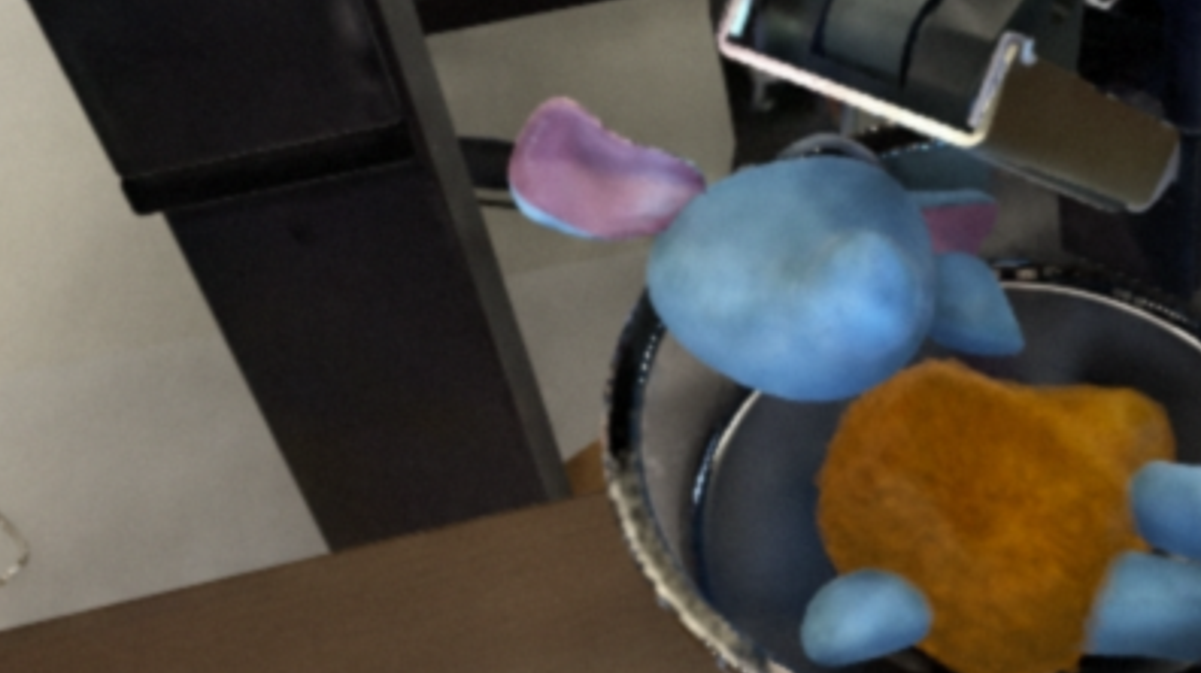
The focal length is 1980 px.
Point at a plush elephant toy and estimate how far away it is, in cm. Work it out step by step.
Pixel: (929, 477)
Endpoints: (645, 145), (1106, 654)
Size in the image = √((1106 − 645)² + (654 − 145)²) = 687 px
Actual size ≈ 8.7 cm
Depth = focal length × actual size / size in the image = 1980 × 8.7 / 687 = 25.1 cm
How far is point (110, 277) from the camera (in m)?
1.40
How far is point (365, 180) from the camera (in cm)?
53.0
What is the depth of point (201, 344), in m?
1.34
